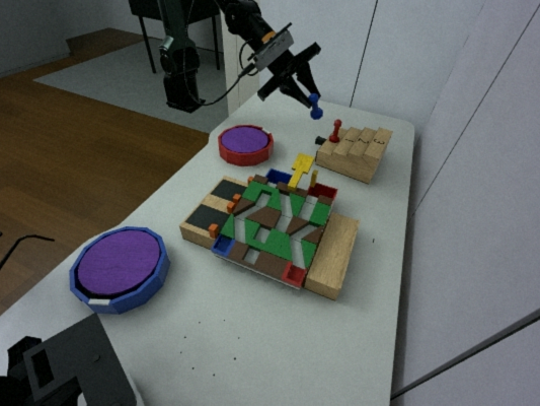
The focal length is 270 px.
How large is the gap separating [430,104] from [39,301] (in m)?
1.114

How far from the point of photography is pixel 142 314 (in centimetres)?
45.8

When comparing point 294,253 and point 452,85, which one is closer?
point 294,253

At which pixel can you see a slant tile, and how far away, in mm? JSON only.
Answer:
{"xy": [304, 248], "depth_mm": 488}

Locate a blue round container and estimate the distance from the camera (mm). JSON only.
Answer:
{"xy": [152, 284], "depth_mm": 463}

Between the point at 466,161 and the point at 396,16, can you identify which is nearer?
the point at 466,161

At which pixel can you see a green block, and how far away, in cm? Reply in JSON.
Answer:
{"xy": [257, 192], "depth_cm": 56.2}

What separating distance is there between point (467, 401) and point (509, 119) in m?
0.341

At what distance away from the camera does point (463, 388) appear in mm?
270

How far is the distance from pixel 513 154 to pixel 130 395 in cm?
45.9

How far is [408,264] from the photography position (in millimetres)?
583

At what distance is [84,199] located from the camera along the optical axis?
1653 mm

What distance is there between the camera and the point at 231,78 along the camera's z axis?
1.910 metres

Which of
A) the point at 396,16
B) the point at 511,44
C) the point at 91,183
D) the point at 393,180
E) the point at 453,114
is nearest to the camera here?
the point at 511,44

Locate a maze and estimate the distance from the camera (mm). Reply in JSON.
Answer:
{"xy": [321, 277], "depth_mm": 466}

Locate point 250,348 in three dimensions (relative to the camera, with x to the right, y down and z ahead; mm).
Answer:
(-29, 224, 425)

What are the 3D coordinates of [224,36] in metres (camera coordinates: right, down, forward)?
(-0.282, -1.046, 1.737)

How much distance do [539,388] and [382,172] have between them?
60.8cm

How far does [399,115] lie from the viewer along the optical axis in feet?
3.115

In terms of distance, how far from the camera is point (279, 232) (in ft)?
1.666

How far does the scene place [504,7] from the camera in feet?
1.702

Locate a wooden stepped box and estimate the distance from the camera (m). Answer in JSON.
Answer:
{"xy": [360, 148], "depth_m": 0.689}
